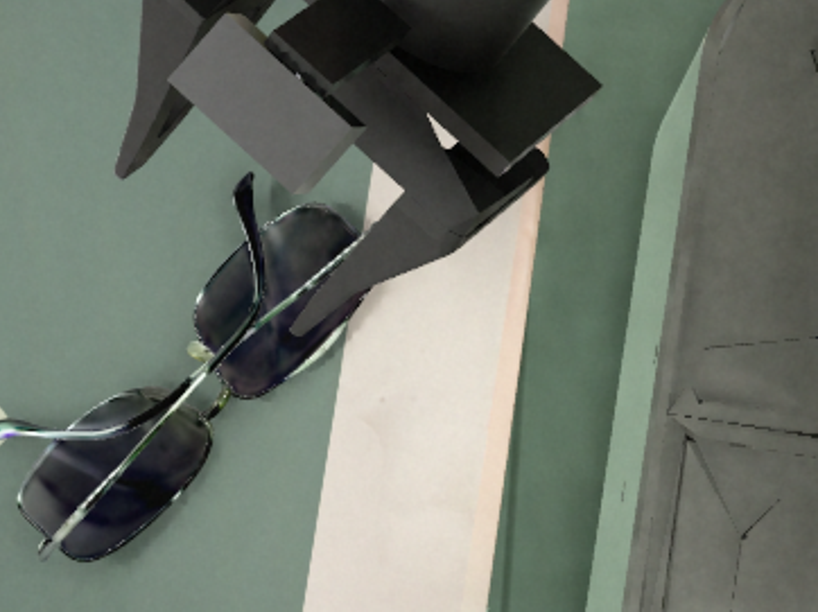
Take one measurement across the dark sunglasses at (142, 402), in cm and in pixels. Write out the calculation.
True size ≈ 13.3 cm
Edges: (22, 516), (340, 215)
Apparent size = √((340 - 22)² + (516 - 215)²) = 438 px
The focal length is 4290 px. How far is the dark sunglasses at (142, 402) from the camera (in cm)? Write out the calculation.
Depth = focal length × true size / apparent size = 4290 × 13.3 / 438 = 130.3 cm
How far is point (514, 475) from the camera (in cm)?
185.3
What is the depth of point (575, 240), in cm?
187.1
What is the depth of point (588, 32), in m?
1.89
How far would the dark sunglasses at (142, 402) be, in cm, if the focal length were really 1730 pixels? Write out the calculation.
Depth = focal length × true size / apparent size = 1730 × 13.3 / 438 = 52.5 cm
